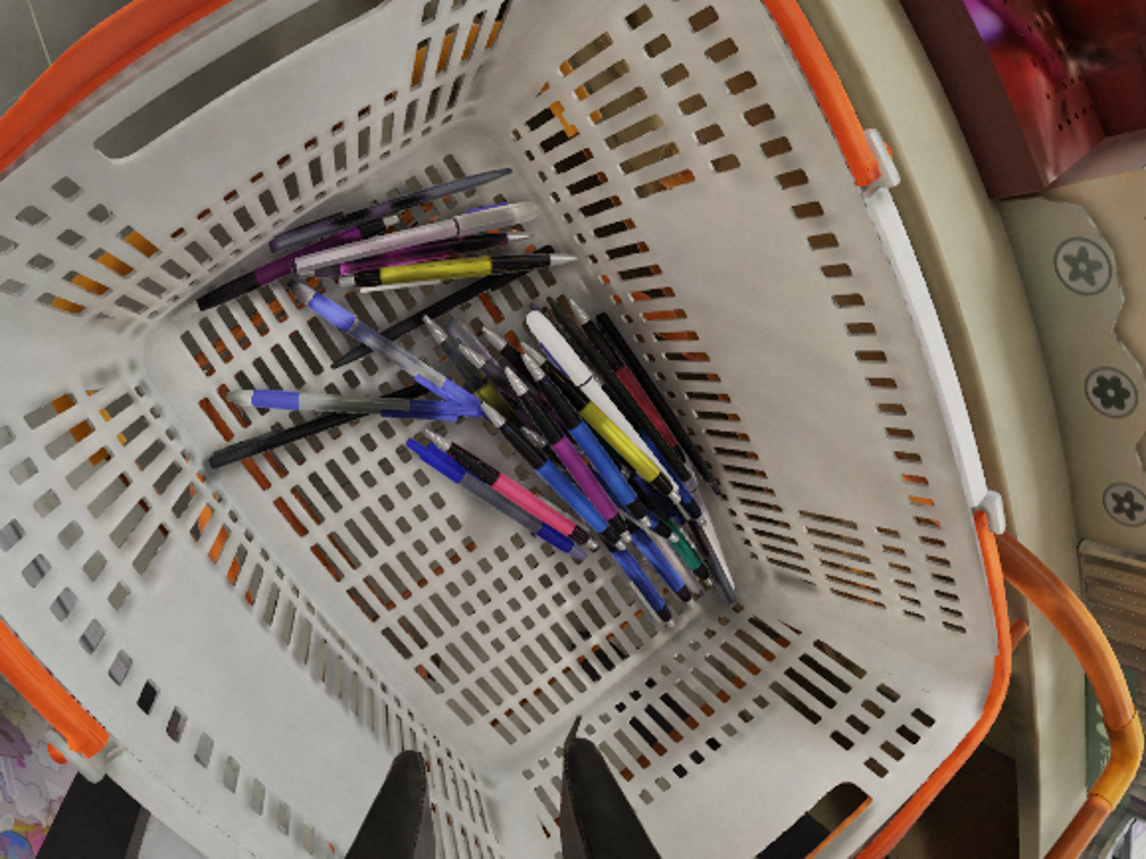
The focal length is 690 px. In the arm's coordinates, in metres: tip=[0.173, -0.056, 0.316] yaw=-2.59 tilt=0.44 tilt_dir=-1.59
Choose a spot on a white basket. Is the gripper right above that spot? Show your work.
White basket: at (264, 709)
Spot straight below the gripper: (359, 460)
Offset right in the picture: about -0.058 m
Offset up in the picture: about -0.090 m
Picture right, in the arm's axes = (cos(yaw), sin(yaw)) = (cos(-2.59), sin(-2.59)) = (-0.852, -0.524)
Picture up, in the arm's axes = (-sin(yaw), cos(yaw)) = (0.524, -0.852)
Move = offset right * picture right + offset up * picture up = -0.058 * (-0.852, -0.524) + (-0.090) * (0.524, -0.852) = (0.002, 0.107) m
Goal = tip + move = (0.173, -0.056) + (0.002, 0.107) = (0.175, 0.051) m
Length of the move = sqrt(0.002^2 + 0.107^2) = 0.107 m
Lined up (within 0.02 m)? 0.107 >= 0.02, so no
